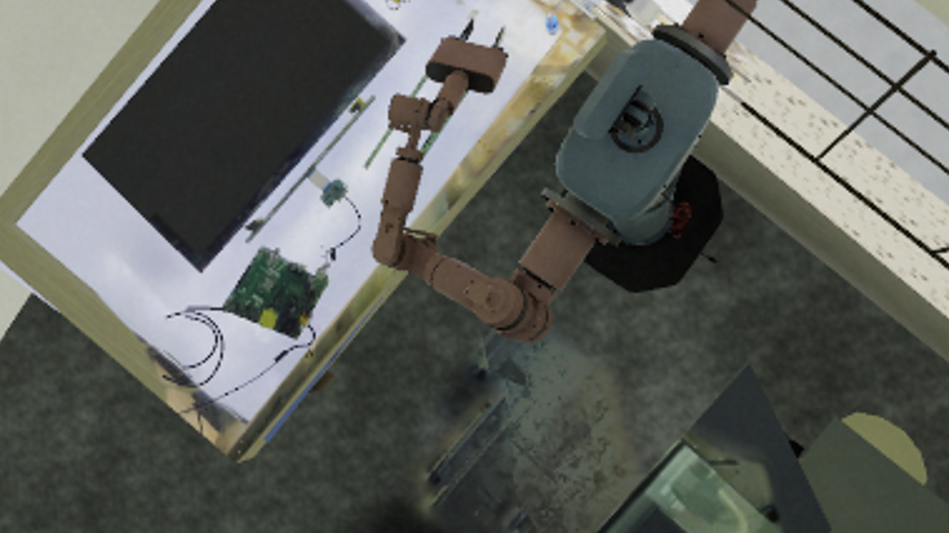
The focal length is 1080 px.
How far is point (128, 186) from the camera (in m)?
2.515
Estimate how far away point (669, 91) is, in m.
1.838
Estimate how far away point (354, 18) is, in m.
2.451
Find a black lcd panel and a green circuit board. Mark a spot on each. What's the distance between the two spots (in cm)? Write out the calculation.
Black lcd panel: pixel (289, 88), depth ≈ 246.8 cm
Green circuit board: pixel (264, 296), depth ≈ 245.6 cm
Difference in the image plane ≈ 47.8 cm
Depth difference = 246.8 − 245.6 = 1.2 cm
Total distance = √(difference in the image plane² + depth difference²) = √(47.8² + 1.2²) = 47.8 cm
